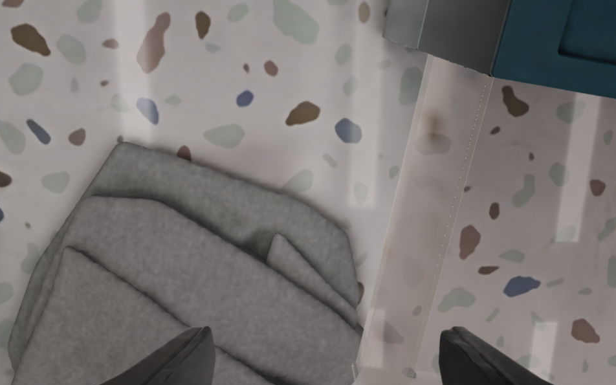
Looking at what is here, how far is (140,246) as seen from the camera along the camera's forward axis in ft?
0.990

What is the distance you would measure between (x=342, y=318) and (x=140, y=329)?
10.8 cm

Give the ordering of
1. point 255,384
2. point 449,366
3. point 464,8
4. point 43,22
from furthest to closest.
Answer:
1. point 255,384
2. point 43,22
3. point 464,8
4. point 449,366

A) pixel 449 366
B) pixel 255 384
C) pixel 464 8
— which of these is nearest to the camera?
pixel 449 366

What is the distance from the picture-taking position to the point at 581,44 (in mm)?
147

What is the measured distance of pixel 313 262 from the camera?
1.060 ft

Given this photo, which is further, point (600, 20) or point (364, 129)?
point (364, 129)

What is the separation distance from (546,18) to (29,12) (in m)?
0.247

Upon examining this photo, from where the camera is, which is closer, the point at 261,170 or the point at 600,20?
the point at 600,20

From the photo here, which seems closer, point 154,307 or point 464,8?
point 464,8

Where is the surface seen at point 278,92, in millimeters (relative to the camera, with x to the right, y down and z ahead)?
(-15, -52, 306)

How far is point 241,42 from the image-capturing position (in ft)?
0.977

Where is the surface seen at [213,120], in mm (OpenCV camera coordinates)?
(-49, -38, 309)

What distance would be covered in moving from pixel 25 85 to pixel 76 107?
0.086 ft

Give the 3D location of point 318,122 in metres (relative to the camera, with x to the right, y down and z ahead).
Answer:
(0.005, -0.037, 0.312)

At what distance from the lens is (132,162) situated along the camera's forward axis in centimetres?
30.2

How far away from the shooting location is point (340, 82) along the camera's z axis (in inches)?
12.07

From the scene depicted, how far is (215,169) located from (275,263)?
60 mm

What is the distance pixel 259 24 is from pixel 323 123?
0.060m

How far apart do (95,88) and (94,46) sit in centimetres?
2.1

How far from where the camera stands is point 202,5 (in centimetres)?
29.2

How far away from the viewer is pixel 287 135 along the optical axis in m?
0.314

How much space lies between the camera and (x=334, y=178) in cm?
32.2
